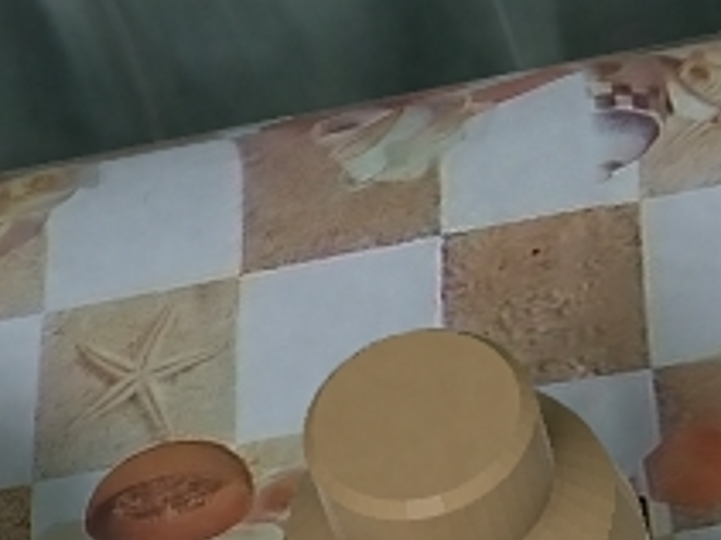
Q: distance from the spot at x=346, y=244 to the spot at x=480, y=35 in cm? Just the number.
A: 57.5
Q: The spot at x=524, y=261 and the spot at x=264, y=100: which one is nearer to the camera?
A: spot at x=524, y=261
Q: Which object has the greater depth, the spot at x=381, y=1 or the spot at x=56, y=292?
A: spot at x=381, y=1
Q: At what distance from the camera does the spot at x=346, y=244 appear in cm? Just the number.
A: 116.2
